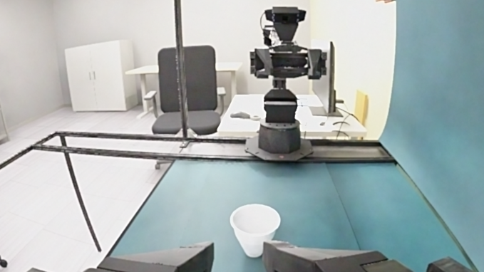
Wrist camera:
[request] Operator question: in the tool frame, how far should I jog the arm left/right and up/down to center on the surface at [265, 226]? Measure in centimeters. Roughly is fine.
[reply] The in-plane displacement from the gripper axis to the surface at [265, 226] amounts to 6 centimeters to the right and 11 centimeters down.
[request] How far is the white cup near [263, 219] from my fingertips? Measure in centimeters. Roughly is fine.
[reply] About 32 centimeters straight-line.
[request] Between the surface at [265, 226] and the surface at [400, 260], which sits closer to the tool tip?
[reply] The surface at [265, 226] is the closer one.
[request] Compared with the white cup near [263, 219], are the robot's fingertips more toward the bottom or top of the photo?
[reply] The robot's fingertips are nearer the bottom of the photo than the white cup near [263, 219].
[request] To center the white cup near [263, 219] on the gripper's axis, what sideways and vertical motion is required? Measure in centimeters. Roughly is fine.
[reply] It's 6 centimeters to the right and 10 centimeters down in the gripper's frame.
